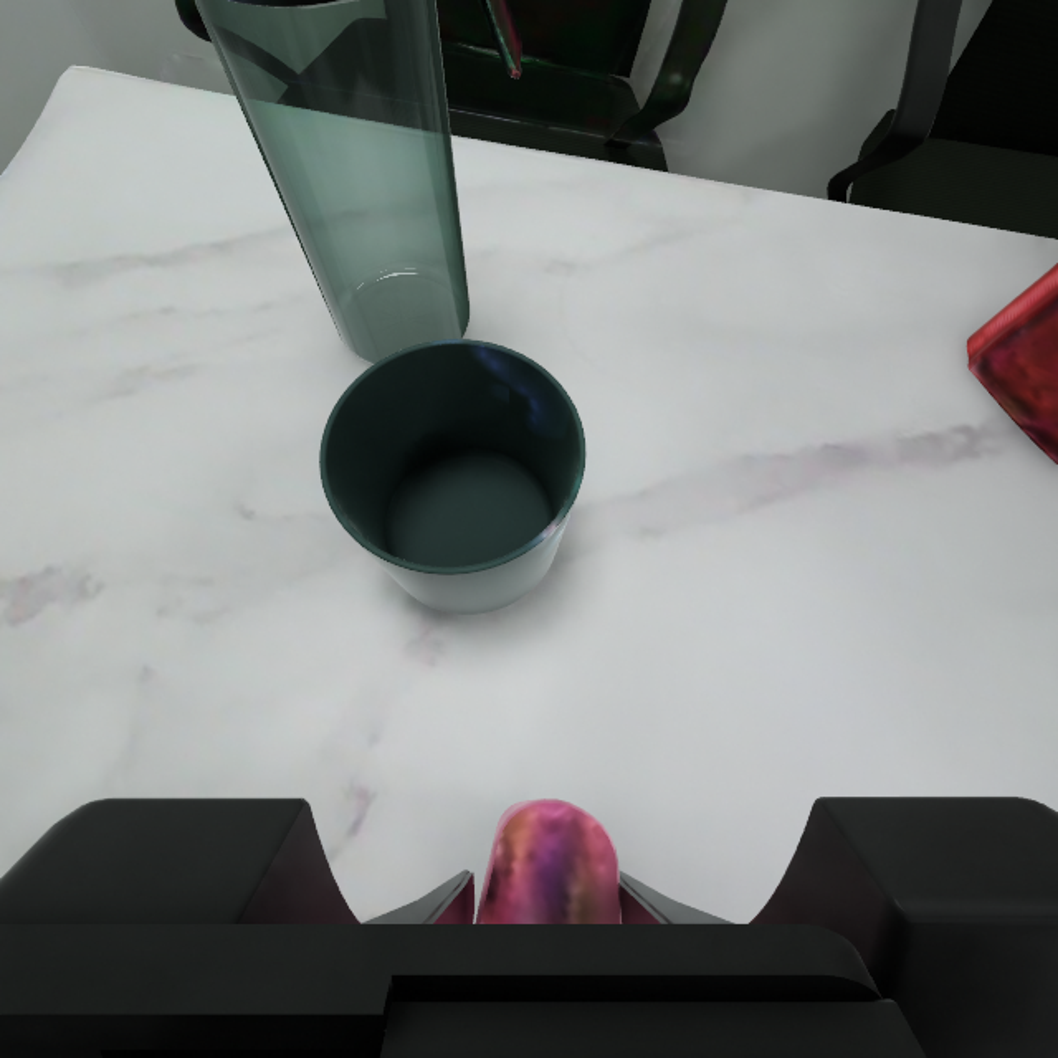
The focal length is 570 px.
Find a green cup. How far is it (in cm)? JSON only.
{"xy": [495, 425], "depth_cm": 26.8}
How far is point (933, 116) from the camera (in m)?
0.55
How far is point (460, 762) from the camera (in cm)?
24.3
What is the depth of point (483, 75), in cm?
86.4
